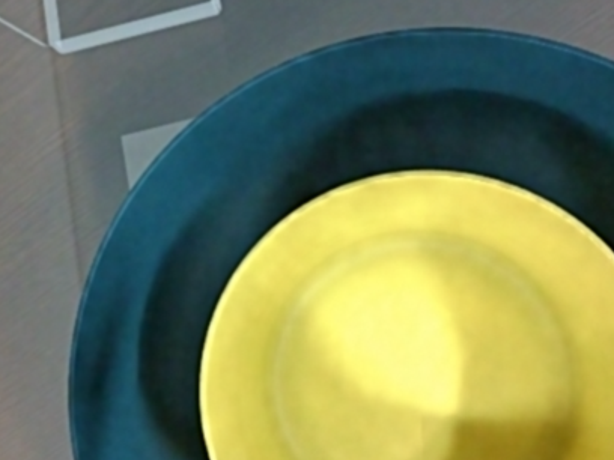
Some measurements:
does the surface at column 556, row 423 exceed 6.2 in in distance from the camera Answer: yes
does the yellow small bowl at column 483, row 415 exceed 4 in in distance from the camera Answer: yes
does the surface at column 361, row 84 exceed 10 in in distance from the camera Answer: no
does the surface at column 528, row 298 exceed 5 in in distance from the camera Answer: yes
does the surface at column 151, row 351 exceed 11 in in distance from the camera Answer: no
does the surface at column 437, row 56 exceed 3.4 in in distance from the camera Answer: yes
